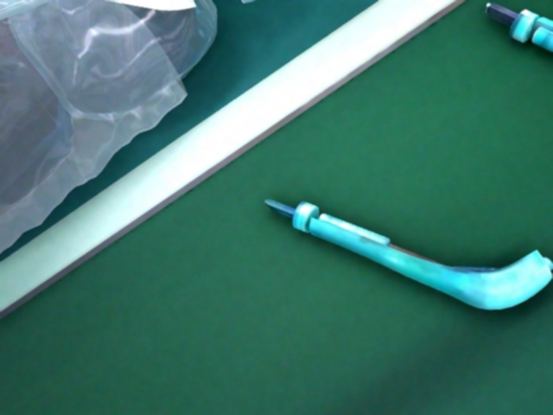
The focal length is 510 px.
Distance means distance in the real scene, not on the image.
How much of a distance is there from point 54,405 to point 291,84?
28.7cm

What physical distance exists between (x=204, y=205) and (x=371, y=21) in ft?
0.632

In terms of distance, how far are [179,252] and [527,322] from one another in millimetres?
233

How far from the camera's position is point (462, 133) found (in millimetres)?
353

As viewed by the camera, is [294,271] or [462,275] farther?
[294,271]

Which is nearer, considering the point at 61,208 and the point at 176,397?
the point at 176,397

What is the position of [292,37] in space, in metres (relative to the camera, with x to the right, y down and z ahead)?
(0.013, -0.136, 0.409)

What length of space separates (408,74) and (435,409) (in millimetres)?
232

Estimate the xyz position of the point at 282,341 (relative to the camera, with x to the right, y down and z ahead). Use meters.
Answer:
(0.004, 0.087, 0.331)

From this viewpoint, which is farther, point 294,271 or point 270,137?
point 270,137

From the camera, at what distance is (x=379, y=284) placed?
0.329 m

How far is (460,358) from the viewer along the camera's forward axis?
0.992ft

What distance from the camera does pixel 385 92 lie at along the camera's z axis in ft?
1.246

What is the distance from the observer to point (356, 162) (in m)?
0.365

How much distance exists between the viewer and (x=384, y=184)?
1.159 feet

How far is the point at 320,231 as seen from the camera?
1.089 feet

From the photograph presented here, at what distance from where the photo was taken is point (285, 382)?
0.321m

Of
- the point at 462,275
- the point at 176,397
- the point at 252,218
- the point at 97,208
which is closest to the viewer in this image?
the point at 462,275

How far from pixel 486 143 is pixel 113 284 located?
28.3cm

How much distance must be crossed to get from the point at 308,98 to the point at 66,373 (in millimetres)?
263

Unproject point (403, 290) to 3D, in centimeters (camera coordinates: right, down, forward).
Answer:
(8.1, 5.3, 32.4)

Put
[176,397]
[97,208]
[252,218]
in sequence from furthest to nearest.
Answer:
1. [97,208]
2. [252,218]
3. [176,397]

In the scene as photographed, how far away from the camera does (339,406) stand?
0.308 meters
